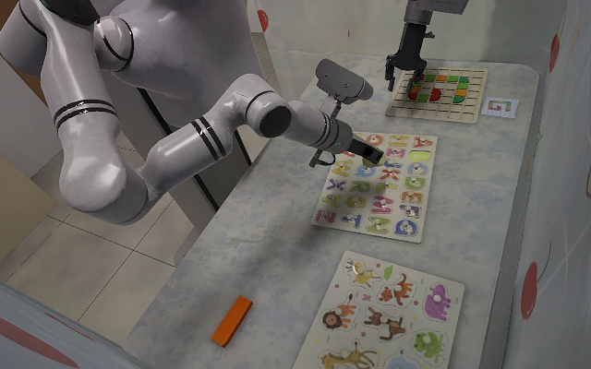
what is distance of the animal peg puzzle board at column 333, row 296 to the camera
[cm] No need to be exact. 66 centimetres
Quick one: the beige wooden grid board at column 441, row 108 or pixel column 236, row 24, which is farther out from the camera? The beige wooden grid board at column 441, row 108
Any idea how far the animal peg puzzle board at column 333, row 296 is from the beige wooden grid board at column 441, row 108? [cm] No need to be exact. 57 centimetres
Distance of pixel column 73, row 255 relative to pixel column 236, row 24? [cm] No need to be exact. 174 centimetres
Please determine whether pixel column 276, row 148 is closer to the camera than the alphabet peg puzzle board at column 415, row 155. Return a boolean. False
how far away is pixel column 415, row 334 from the camera in this shot
[cm] No need to be exact. 59 centimetres
Is pixel column 368, row 135 located more distant from the camera compared to pixel column 73, row 255? Return a boolean. False
